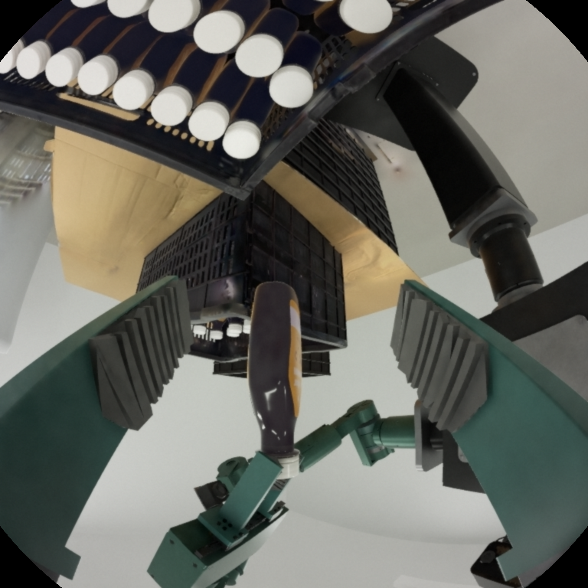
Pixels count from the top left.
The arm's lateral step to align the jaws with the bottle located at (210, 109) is 72 millimeters left.
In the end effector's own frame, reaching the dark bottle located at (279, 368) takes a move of 9 millimeters left, 80 millimeters down and 83 millimeters forward.
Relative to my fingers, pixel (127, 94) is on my left.
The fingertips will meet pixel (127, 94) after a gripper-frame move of 147 millimeters left, 154 millimeters up and 124 millimeters forward.
